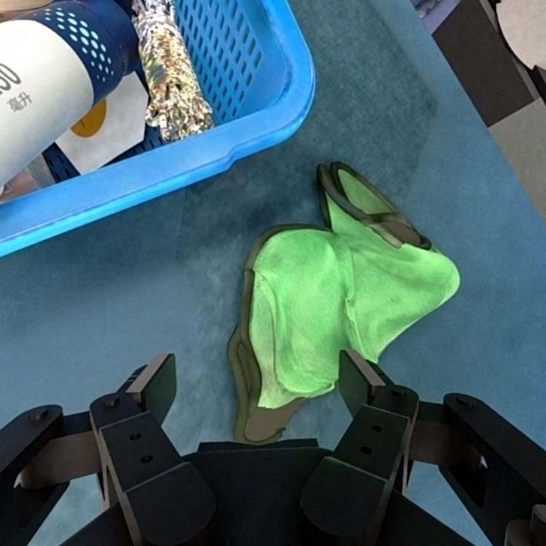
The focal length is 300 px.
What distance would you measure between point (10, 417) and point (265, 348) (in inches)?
7.64

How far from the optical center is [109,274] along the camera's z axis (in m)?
0.242

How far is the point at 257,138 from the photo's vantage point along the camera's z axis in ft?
0.523

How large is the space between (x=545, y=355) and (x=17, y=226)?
0.461 metres

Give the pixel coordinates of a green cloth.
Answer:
(291, 280)

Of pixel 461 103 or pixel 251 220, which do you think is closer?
pixel 251 220

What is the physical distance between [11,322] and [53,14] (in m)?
0.202

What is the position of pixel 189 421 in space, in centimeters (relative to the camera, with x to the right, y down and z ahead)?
(-6.9, 12.2, 24.9)

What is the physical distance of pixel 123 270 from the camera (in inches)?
9.63

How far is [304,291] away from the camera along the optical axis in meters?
0.229

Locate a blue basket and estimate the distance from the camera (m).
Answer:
(151,175), 0.148 m

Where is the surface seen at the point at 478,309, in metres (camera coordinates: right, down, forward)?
(0.209, 0.037, 0.311)

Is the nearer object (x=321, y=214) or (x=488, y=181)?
(x=321, y=214)

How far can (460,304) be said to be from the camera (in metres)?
0.307

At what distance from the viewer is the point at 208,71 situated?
0.239m

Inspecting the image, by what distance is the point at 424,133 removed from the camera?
30.9 cm

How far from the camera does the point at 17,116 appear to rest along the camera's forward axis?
0.435ft

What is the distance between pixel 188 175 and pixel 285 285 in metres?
0.110

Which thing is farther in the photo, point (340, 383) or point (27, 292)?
point (27, 292)
